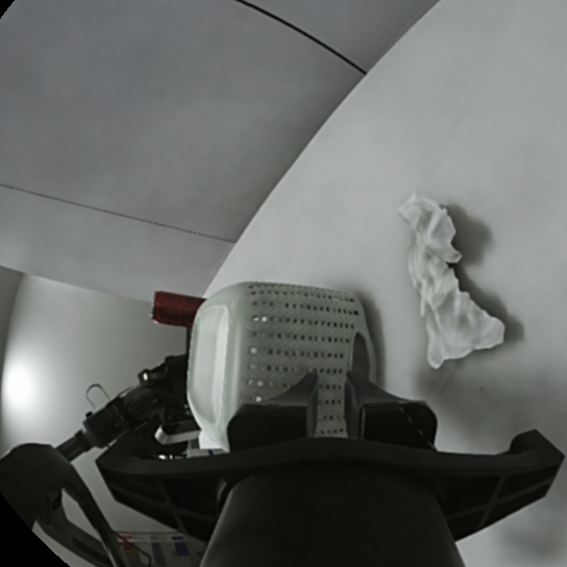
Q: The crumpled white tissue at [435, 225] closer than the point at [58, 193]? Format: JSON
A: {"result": true}
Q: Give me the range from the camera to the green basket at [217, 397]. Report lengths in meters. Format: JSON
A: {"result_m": 0.186}
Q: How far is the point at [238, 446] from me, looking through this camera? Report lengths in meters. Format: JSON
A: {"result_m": 0.076}
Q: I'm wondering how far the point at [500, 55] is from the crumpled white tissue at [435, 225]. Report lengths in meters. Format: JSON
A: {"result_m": 0.154}
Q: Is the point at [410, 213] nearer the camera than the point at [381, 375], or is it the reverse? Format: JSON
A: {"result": "point at [410, 213]"}
